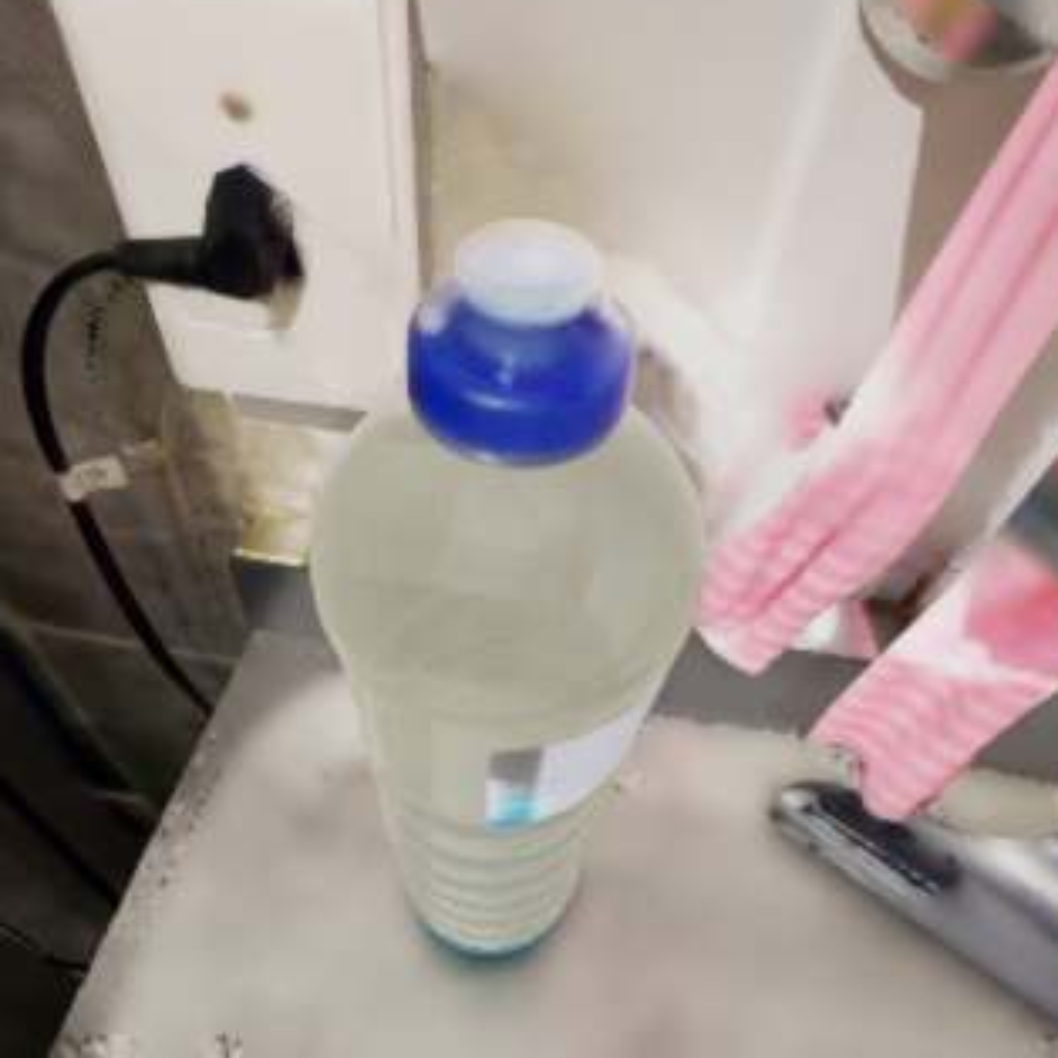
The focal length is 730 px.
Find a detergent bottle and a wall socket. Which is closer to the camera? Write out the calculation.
Detergent bottle: pixel (584, 611), depth ≈ 8.7 cm
Wall socket: pixel (224, 126), depth ≈ 16.4 cm
Comparison: 8.7 < 16.4
Closer: detergent bottle
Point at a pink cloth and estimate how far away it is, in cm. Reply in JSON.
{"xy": [800, 550], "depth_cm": 13.2}
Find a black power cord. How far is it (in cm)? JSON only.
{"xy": [190, 271], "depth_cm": 17.1}
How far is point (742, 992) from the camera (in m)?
0.22
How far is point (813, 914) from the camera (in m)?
0.23
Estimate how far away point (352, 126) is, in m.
0.16
